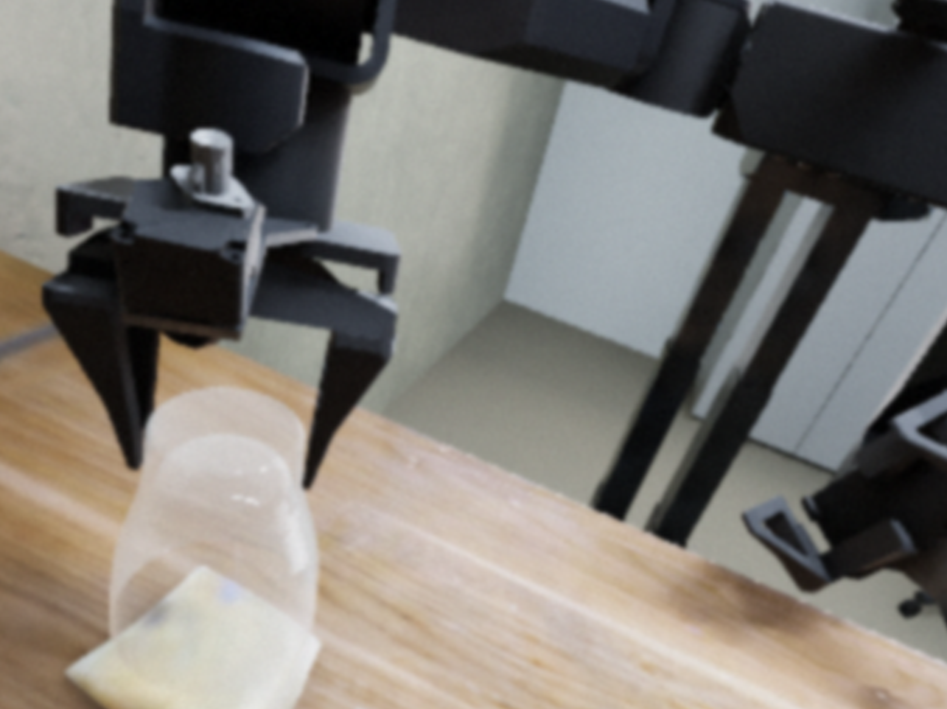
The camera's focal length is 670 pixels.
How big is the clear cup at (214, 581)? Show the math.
Real size ≈ 12.6 cm
Edges: (214, 386), (214, 694)
Size in the image = 694 − 386 = 308 px
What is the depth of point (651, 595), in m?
0.46
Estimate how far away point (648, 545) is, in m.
0.51
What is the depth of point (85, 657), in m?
0.32
